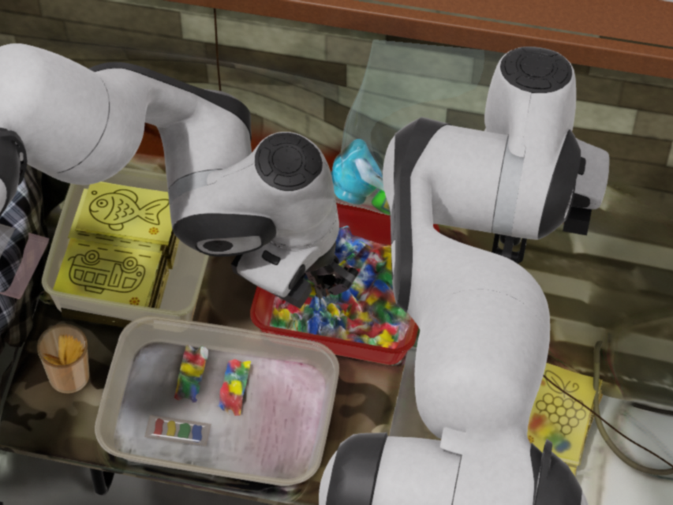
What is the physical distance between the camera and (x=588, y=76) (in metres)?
2.133

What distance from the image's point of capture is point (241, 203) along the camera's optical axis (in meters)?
2.025

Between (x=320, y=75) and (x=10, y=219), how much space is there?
0.426m

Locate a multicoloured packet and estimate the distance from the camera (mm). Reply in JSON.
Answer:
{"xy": [237, 379], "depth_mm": 2330}

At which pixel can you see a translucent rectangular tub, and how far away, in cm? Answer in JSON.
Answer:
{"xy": [121, 359], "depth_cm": 233.4}

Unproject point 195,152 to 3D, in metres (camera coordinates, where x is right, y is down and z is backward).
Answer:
(-0.152, -0.107, -2.056)

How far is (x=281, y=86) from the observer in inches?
91.30

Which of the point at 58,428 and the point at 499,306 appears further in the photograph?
the point at 58,428

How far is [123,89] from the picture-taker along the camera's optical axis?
1895mm

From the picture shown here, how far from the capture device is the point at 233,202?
6.644 ft

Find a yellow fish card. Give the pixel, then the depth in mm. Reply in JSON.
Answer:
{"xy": [112, 207], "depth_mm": 2432}

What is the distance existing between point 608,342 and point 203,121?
0.755 m

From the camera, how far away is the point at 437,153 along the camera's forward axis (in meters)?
1.805

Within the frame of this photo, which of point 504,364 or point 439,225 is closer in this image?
point 504,364

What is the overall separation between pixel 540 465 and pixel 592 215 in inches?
33.46

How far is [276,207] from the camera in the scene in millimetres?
2024

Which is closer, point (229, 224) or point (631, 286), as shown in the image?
point (229, 224)

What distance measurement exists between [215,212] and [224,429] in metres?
0.376

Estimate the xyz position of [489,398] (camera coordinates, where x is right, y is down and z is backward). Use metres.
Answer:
(0.122, 0.116, -1.529)

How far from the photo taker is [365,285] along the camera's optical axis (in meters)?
2.405
